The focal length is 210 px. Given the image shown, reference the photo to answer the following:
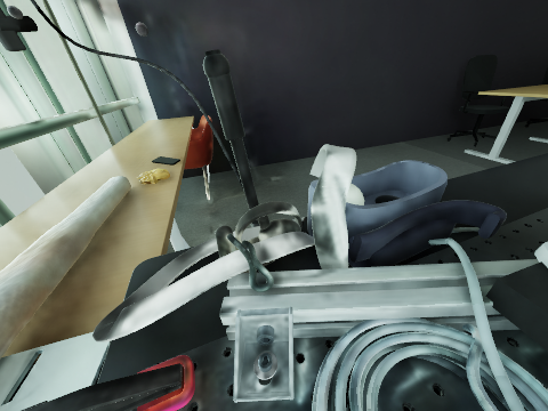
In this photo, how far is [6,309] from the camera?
0.317m

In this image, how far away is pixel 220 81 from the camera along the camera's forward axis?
0.705 feet

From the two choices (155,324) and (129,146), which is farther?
(129,146)

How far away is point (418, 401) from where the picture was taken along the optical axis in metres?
0.129

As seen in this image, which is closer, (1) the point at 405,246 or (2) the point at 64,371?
(1) the point at 405,246

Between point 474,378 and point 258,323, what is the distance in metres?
0.132

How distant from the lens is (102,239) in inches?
22.06

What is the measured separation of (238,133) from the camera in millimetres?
243

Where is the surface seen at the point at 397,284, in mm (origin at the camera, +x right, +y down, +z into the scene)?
(104, 66, 170)

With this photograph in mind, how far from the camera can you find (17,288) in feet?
1.123

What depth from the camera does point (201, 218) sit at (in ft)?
6.207

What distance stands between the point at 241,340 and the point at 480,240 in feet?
0.945

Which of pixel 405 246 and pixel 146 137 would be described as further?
pixel 146 137

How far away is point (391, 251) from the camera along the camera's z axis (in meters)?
0.205

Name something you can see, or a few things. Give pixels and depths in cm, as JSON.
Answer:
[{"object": "coiled gray cable", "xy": [356, 346], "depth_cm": 14.4}]

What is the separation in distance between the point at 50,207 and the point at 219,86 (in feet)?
2.829

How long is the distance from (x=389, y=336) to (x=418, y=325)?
0.073 ft

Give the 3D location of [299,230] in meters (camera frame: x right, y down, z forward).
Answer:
(0.030, 0.027, 0.228)
